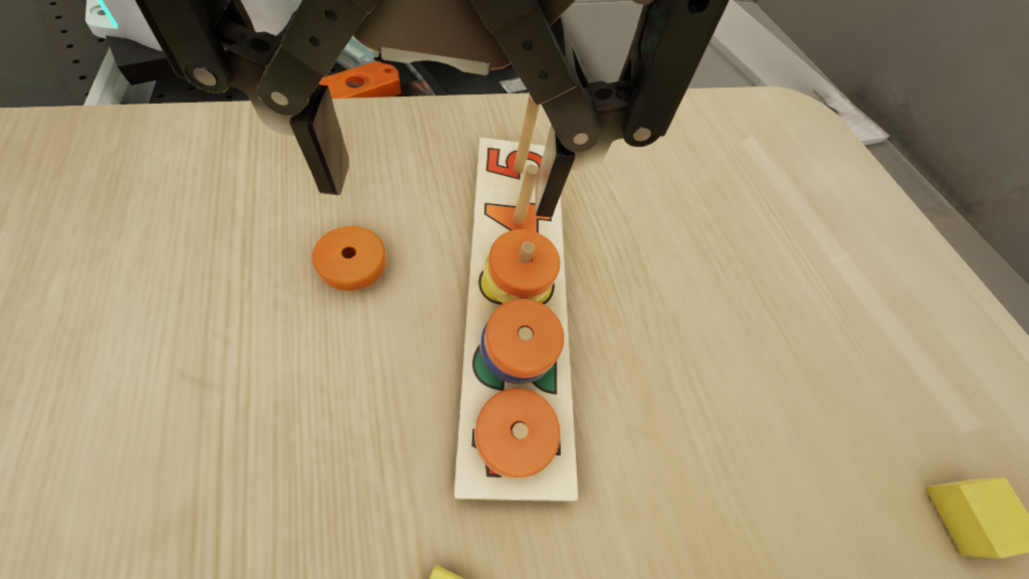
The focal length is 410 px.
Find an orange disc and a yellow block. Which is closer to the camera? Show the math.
Orange disc: at (534, 453), depth ≈ 17.2 cm
Yellow block: at (992, 516), depth ≈ 19.5 cm
Depths: 17.2 < 19.5
Answer: orange disc
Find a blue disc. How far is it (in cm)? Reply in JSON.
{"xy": [509, 379], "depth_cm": 18.9}
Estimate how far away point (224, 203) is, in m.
0.235
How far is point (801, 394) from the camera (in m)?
0.231
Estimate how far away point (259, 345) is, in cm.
20.0
